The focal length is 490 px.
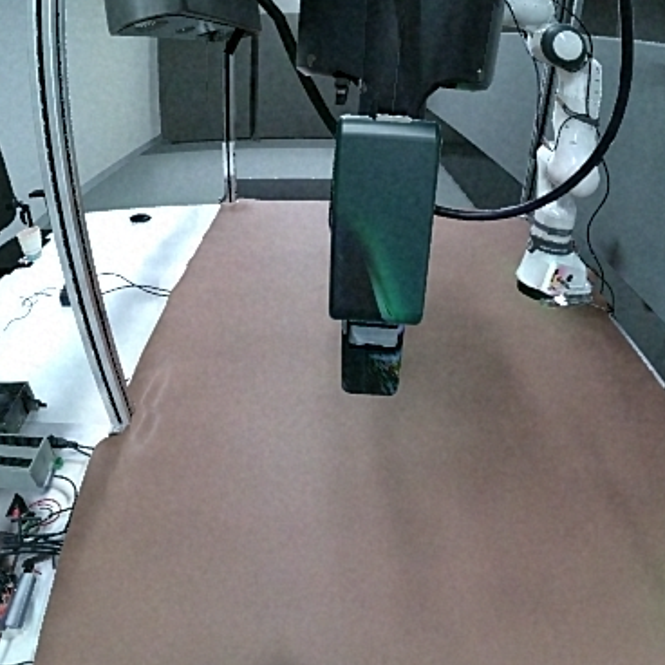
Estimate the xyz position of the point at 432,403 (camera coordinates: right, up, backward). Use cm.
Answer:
(19.0, -13.5, -90.2)

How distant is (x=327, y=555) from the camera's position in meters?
0.63

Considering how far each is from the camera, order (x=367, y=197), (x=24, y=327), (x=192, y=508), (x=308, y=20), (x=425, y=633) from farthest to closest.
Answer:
(x=24, y=327) > (x=192, y=508) > (x=425, y=633) > (x=308, y=20) > (x=367, y=197)

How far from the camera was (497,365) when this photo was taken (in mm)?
1002

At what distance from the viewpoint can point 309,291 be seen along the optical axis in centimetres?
125.7

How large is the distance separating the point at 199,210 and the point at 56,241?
4.107ft

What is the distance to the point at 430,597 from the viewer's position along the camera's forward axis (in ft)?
1.88

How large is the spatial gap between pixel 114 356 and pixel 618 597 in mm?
884

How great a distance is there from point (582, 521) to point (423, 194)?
734 millimetres

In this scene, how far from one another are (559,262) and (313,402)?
76.1cm

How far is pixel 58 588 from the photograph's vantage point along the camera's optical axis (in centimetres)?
56.5

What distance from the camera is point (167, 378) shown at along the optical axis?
960 mm

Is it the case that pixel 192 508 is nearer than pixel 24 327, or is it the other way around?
pixel 192 508

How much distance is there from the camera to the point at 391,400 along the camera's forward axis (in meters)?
0.91

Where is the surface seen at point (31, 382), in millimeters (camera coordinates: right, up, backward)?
(-692, -96, -968)

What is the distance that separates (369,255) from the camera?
0.13m

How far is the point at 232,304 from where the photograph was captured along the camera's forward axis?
1.20m

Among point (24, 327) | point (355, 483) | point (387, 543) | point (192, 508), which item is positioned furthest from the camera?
point (24, 327)

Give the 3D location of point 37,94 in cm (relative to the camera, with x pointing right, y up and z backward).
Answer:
(-39.7, 31.5, -51.4)

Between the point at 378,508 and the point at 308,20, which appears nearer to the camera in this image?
the point at 308,20

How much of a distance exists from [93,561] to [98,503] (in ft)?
0.35

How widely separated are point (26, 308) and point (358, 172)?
1.44 m
